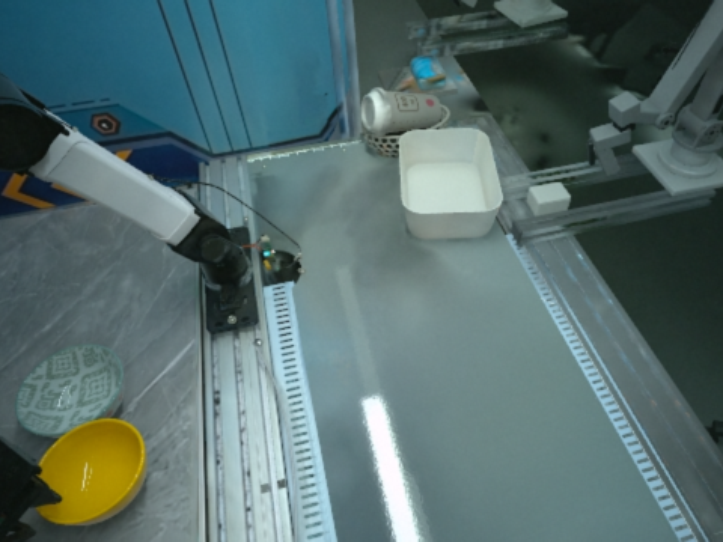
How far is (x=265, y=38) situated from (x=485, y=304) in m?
0.56

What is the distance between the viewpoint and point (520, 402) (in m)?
0.67

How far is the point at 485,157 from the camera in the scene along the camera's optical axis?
3.045 ft

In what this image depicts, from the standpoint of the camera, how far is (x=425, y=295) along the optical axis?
794 millimetres

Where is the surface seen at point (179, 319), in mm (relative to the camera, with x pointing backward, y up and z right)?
(-797, -71, -259)

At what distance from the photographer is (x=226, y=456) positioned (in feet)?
2.15

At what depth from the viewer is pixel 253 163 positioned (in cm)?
103.4

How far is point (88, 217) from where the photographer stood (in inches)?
37.77

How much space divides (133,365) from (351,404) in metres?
0.30

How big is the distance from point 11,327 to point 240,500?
0.45m

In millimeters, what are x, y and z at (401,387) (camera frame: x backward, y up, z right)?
(-697, -152, 53)

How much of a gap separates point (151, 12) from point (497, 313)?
0.69m

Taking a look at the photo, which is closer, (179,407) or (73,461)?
(73,461)

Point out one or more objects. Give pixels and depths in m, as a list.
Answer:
- pale plastic tub (461,172): 0.972 m
- yellow bowl (109,461): 0.646 m
- lidded cup (410,115): 0.944 m
- light green patterned bowl (68,375): 0.714 m

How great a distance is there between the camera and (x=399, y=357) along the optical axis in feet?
2.39

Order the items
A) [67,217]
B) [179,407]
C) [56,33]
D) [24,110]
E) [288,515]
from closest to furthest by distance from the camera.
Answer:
[24,110], [288,515], [179,407], [56,33], [67,217]

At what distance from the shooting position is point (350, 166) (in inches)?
39.74

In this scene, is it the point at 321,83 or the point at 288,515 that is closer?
the point at 288,515
